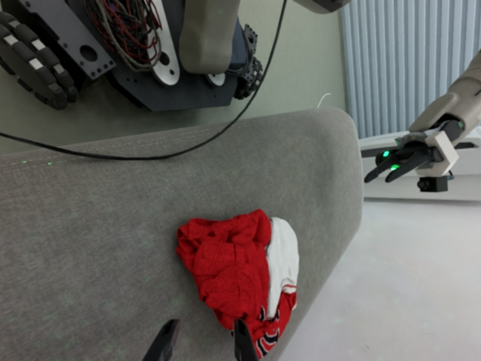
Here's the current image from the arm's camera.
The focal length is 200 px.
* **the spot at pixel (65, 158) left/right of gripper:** Left
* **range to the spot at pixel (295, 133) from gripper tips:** 41.3 centimeters
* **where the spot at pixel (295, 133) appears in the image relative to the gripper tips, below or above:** Above
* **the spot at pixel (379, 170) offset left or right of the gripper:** Right by 32.9 centimeters
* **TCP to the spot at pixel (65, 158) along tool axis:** 4.3 centimeters
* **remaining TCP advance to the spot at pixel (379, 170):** 25.5 centimeters
